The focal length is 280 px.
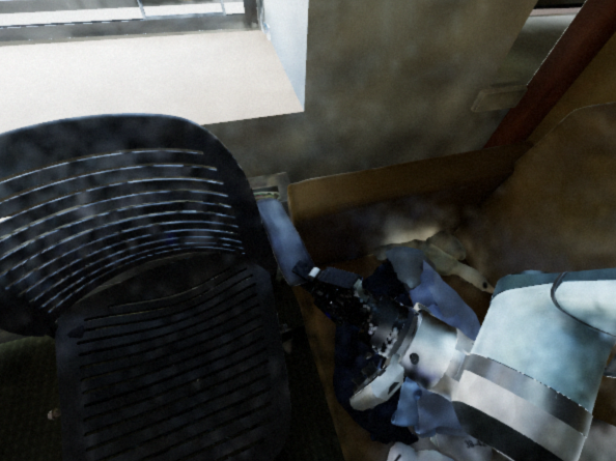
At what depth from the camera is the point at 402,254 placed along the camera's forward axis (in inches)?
29.65

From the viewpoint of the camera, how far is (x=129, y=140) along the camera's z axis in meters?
0.450

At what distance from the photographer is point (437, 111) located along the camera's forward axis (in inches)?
30.38

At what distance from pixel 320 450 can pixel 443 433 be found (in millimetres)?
576

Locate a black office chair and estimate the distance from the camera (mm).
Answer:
(205, 314), 706 mm

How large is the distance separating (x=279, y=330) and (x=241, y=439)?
20.7 centimetres

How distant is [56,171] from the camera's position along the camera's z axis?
0.440 m

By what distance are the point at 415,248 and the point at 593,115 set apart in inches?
17.90

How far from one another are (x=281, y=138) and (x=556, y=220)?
0.646 metres

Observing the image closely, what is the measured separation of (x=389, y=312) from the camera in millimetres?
367

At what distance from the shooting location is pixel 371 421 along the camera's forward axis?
0.548m

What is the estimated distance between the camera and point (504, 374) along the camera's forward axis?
253 millimetres

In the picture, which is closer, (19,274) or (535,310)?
(535,310)

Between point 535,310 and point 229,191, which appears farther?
point 229,191

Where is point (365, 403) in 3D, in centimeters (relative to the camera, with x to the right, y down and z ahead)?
(6.8, 20.5, 33.5)

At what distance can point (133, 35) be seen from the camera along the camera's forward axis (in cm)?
82.7

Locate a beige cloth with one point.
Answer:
(444, 256)

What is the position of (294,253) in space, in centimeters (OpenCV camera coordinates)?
(-2.3, 3.6, 44.9)
